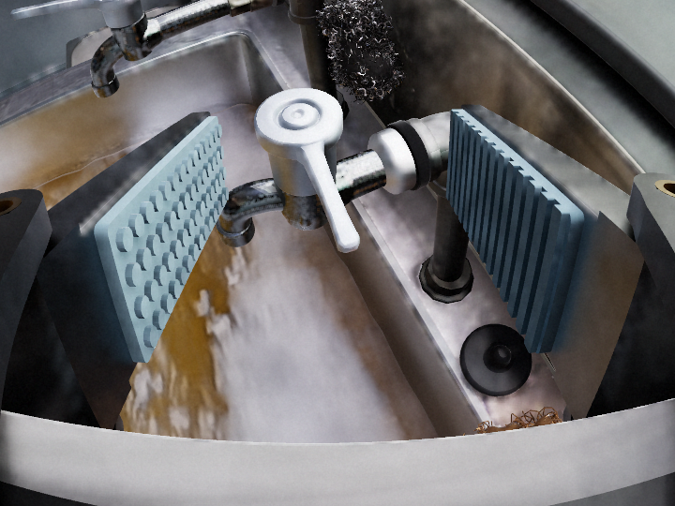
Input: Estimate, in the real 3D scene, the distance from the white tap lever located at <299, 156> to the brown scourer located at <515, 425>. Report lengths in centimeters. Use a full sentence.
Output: The distance from the white tap lever located at <299, 156> to the brown scourer located at <515, 425> is 19.2 centimetres.
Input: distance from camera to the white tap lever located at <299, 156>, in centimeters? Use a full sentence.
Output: From the viewpoint of this photo, the white tap lever located at <299, 156> is 13.8 centimetres away.
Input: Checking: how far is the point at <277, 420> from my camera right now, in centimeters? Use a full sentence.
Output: The camera sees the point at <277, 420> at a depth of 36.5 centimetres.
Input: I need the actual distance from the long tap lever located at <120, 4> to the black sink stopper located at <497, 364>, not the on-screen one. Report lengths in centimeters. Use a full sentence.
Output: The real-world distance between the long tap lever located at <120, 4> and the black sink stopper located at <497, 364> is approximately 29.6 centimetres.
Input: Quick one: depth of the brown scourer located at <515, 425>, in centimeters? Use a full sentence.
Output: From where the picture was taken, the brown scourer located at <515, 425> is about 23.5 centimetres away.
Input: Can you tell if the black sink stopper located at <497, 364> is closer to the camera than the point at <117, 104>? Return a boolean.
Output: true
